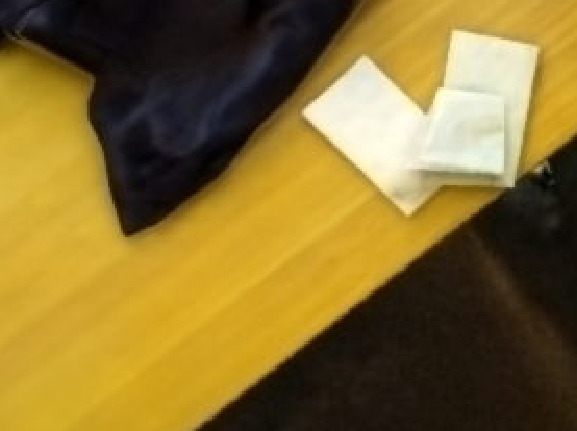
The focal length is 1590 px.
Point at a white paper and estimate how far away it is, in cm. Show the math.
Position in the image: (365, 117)
Edges: (333, 83), (439, 189)
Span in pixels = sqrt((439 - 333)^2 + (189 - 83)^2) = 150 px
Actual span ≈ 19.6 cm
Distance = focal length * actual span / span in pixels = 1590 * 19.6 / 150 = 207.8 cm
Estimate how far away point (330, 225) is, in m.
2.044
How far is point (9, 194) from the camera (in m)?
2.040
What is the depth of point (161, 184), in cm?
202.7
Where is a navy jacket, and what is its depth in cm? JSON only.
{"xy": [171, 28], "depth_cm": 204.0}
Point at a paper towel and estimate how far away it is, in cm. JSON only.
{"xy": [471, 67], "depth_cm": 208.1}
